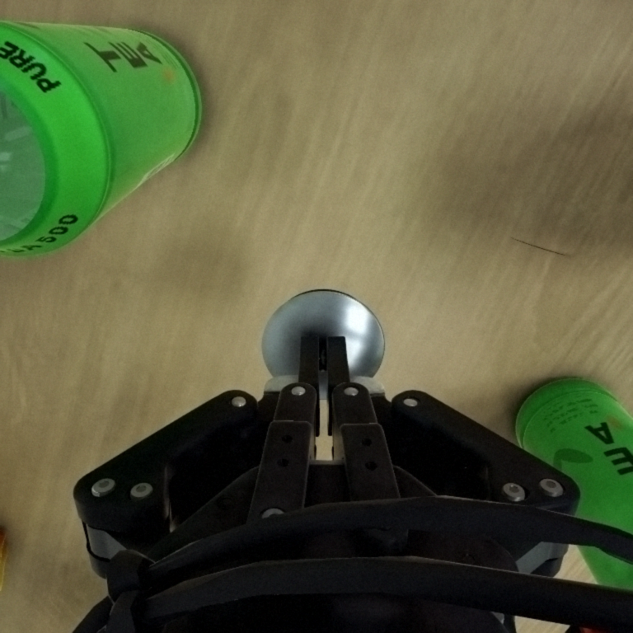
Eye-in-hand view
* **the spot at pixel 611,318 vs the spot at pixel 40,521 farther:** the spot at pixel 40,521
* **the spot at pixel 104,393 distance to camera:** 37.2 centimetres
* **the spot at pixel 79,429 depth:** 38.4 centimetres
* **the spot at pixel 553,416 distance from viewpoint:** 34.2 centimetres
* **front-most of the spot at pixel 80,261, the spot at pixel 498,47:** the spot at pixel 498,47
